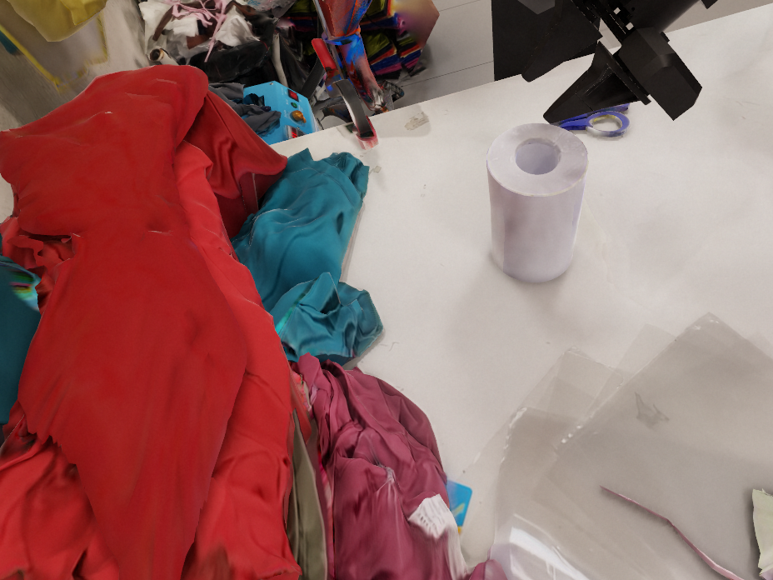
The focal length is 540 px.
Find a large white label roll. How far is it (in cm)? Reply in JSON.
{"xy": [541, 206], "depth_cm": 47.5}
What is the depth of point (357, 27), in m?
0.692
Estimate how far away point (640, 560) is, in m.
0.436
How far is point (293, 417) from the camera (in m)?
0.429
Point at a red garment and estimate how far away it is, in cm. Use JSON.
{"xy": [132, 377], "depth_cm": 38.1}
